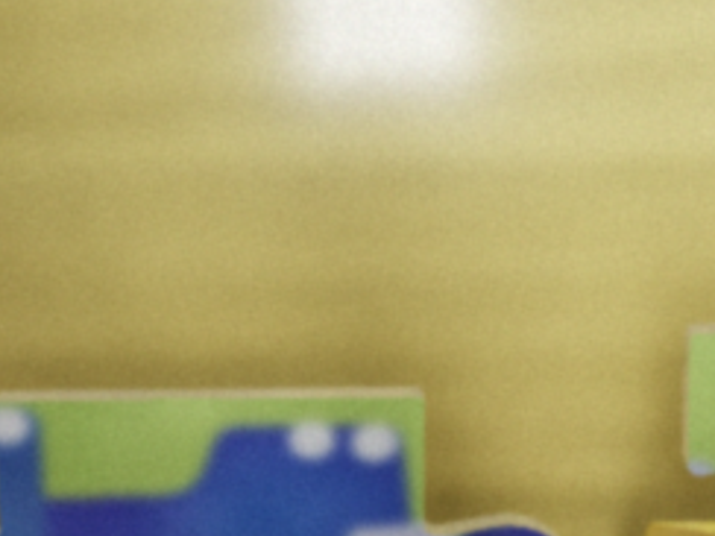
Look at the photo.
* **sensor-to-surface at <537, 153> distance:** 5 inches
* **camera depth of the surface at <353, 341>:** 6 inches
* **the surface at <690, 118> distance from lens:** 5 inches
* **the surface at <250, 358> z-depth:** 6 inches
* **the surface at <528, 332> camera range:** 6 inches
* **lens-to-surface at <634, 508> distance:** 6 inches
